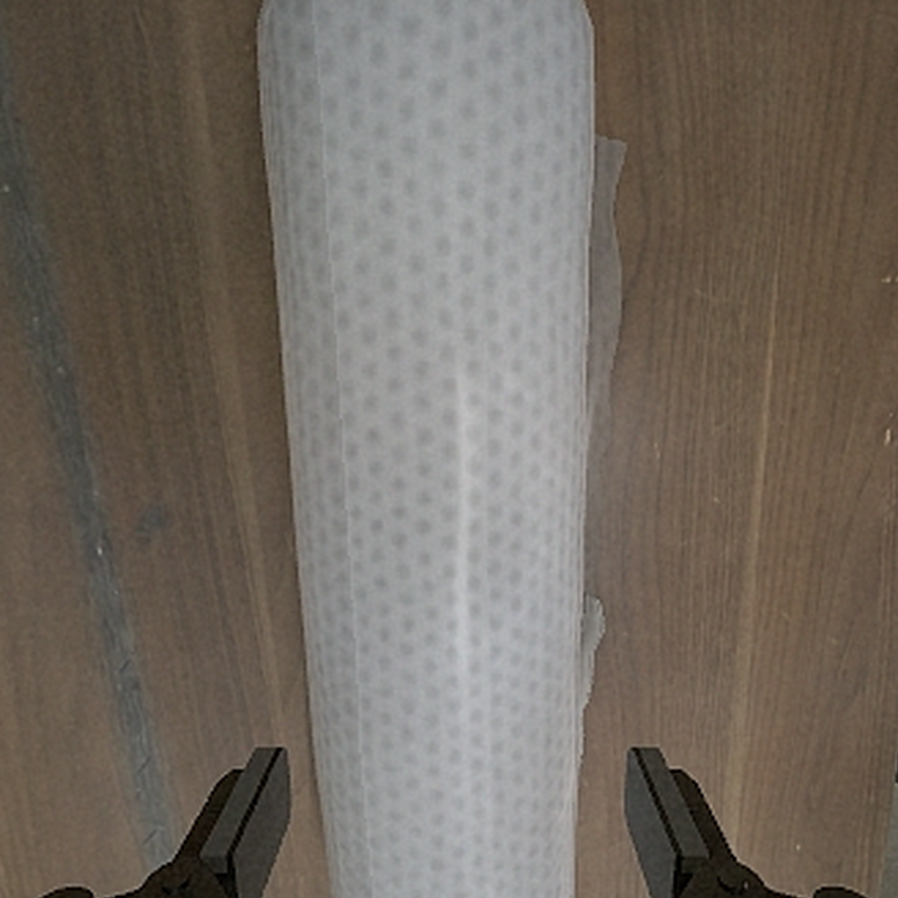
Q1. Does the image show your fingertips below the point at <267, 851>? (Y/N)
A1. N.

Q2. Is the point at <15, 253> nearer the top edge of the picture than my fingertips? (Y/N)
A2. Y.

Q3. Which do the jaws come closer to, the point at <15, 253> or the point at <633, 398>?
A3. point at <633, 398>

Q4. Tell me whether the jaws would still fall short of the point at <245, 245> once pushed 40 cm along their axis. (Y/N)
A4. N.

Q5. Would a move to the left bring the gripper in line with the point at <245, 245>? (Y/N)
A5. Y.

